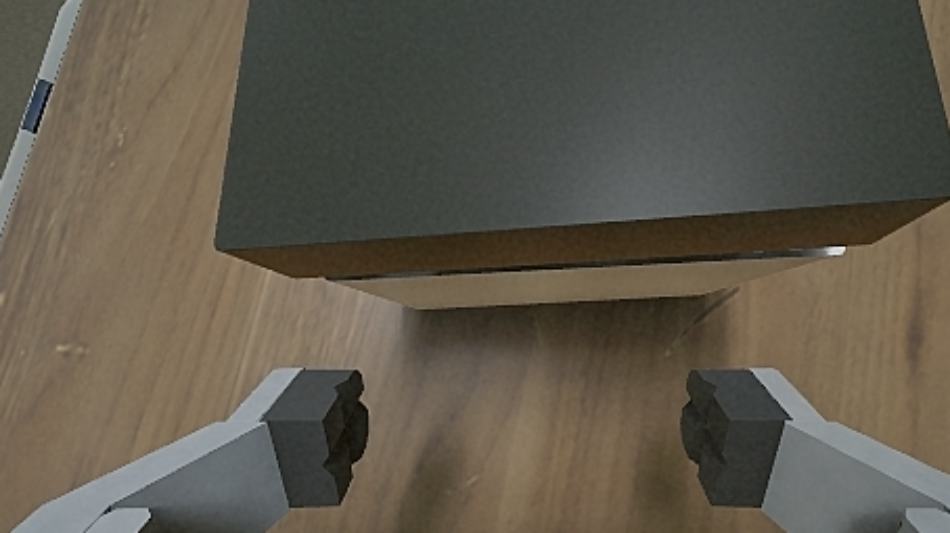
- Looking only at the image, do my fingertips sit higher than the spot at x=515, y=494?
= Yes.
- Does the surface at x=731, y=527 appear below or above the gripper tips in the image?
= Below.
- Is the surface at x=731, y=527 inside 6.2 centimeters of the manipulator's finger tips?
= No.
